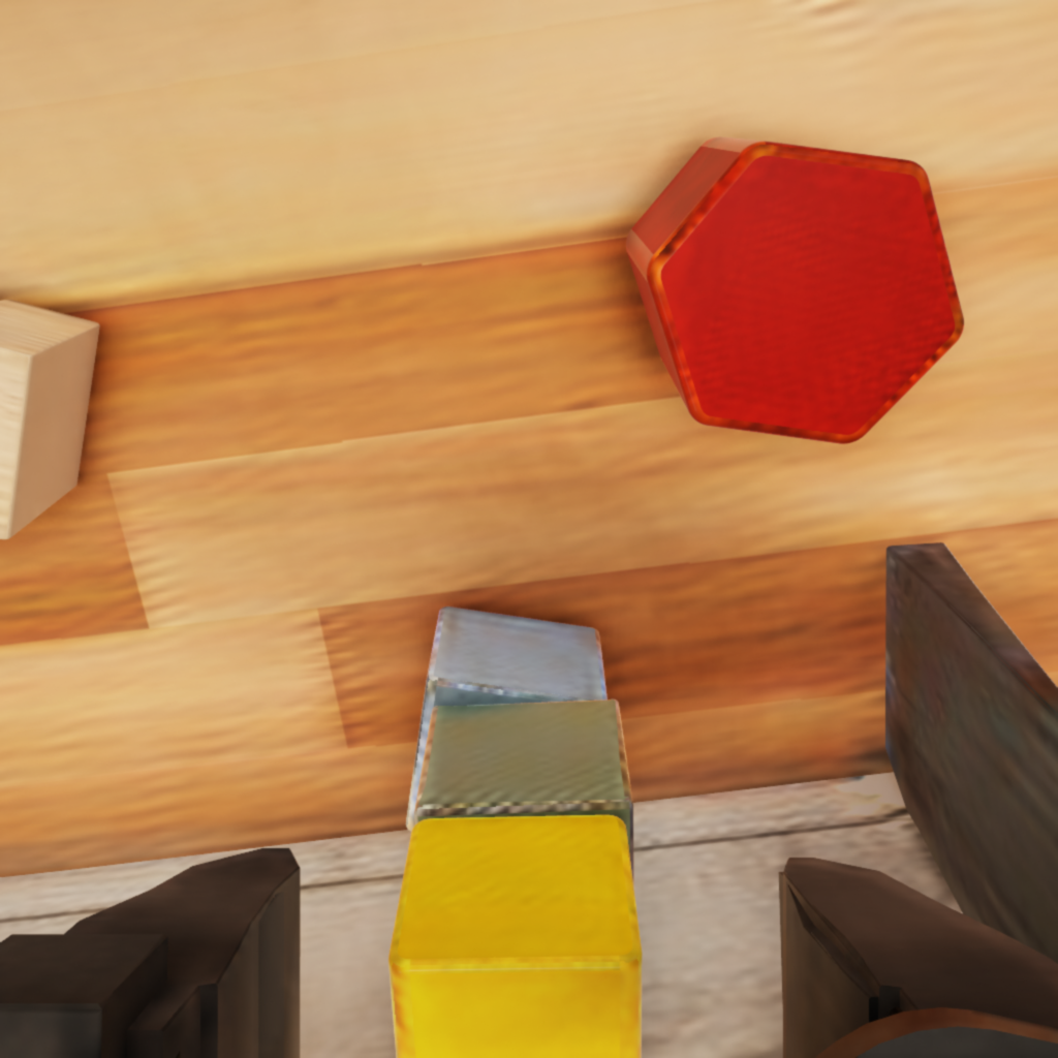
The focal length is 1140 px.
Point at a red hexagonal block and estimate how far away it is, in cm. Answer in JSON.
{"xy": [785, 255], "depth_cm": 14.6}
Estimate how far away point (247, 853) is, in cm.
12.4
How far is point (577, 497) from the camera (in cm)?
20.1
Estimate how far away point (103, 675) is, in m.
0.214
